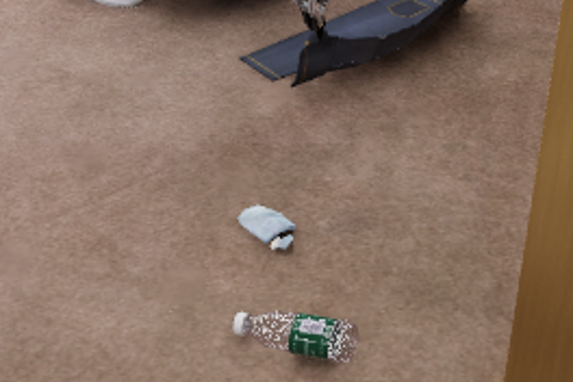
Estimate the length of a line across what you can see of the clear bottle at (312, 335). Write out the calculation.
Real size ≈ 16.4 cm
Endpoints: (243, 321), (357, 345)
Apparent size = sqrt((357 - 243)^2 + (345 - 321)^2) = 116 px
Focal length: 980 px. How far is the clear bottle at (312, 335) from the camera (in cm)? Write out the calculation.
Distance = focal length * real size / apparent size = 980 * 16.4 / 116 = 138.6 cm
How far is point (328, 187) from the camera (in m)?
1.615
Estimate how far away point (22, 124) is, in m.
1.724
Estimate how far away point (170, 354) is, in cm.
132.1
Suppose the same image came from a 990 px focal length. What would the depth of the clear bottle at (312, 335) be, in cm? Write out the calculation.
Distance = focal length * real size / apparent size = 990 * 16.4 / 116 = 140.0 cm
